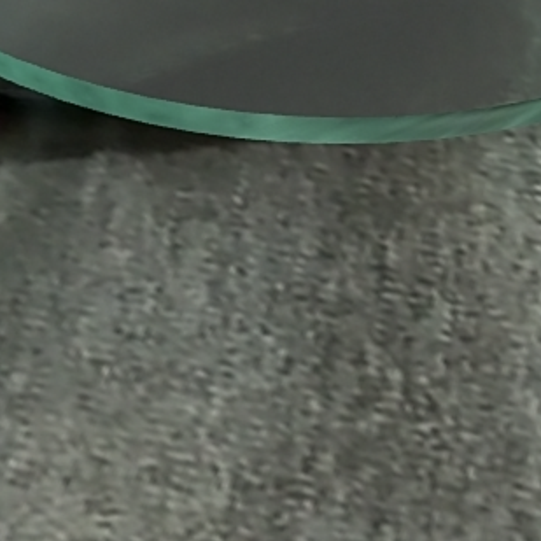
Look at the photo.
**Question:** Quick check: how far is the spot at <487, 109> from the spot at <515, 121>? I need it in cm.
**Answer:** 1.0 centimeters

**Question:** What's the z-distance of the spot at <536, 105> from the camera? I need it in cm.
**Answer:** 29.6 centimeters

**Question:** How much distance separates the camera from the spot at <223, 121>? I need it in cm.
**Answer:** 29.0 centimeters

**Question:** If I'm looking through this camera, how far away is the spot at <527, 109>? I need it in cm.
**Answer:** 29.6 centimeters

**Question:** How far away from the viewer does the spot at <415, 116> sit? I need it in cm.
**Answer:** 28.9 centimeters

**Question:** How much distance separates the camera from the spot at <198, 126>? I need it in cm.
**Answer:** 29.2 centimeters

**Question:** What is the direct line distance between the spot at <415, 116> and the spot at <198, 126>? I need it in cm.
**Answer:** 4.9 centimeters

